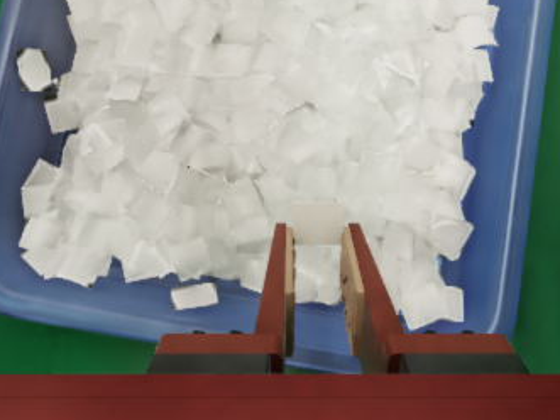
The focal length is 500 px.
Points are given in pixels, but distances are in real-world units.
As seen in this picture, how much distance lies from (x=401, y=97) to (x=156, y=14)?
12.8 cm

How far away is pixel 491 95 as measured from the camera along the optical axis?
0.243 m

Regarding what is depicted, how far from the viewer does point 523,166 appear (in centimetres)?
22.0

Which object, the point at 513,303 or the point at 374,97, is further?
the point at 374,97

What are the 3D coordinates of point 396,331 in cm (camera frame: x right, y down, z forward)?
(2.7, 2.8, 11.5)

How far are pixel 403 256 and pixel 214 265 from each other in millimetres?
91

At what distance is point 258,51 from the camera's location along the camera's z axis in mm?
251

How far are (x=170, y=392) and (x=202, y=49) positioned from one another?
0.644 feet

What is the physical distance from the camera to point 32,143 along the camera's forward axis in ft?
0.811

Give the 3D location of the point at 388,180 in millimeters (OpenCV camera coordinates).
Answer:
(53, -14, 242)

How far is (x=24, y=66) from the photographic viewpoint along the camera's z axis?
0.766 ft

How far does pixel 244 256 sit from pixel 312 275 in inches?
1.37

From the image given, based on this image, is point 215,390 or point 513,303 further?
point 513,303

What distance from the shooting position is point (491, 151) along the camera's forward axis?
235 millimetres

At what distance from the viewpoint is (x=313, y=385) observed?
0.287 feet

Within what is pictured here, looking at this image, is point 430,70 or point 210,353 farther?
point 430,70

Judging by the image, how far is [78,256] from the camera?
235 millimetres

